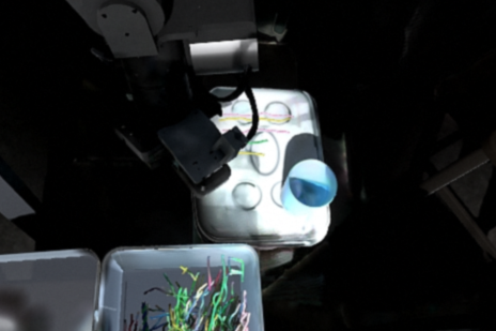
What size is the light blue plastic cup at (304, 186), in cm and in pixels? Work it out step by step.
True size ≈ 7.2 cm
Endpoints: (286, 177), (331, 200)
Size in the image = √((331 - 286)² + (200 - 177)²) = 51 px
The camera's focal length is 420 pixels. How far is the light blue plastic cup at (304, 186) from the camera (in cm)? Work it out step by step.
Depth = focal length × true size / size in the image = 420 × 7.2 / 51 = 59.3 cm
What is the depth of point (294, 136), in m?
0.717
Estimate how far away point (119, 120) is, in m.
0.445
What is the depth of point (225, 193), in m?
0.662
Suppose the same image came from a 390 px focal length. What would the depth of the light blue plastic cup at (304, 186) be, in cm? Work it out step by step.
Depth = focal length × true size / size in the image = 390 × 7.2 / 51 = 55.1 cm
